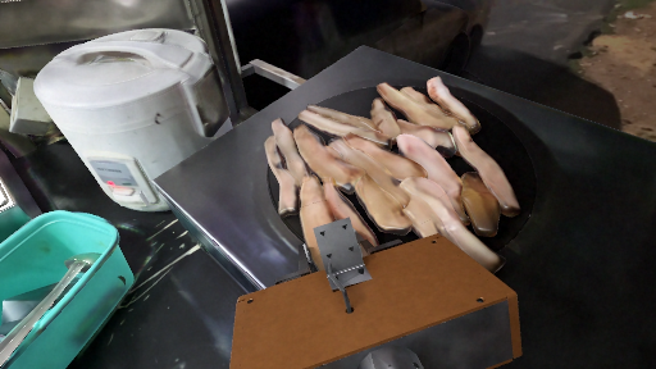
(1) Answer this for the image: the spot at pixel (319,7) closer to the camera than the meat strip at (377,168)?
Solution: no
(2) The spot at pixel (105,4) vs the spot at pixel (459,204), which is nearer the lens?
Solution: The spot at pixel (459,204) sits closer.
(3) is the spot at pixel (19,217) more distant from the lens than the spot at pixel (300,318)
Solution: yes
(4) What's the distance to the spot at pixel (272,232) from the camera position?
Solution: I'd estimate 36.8 centimetres.
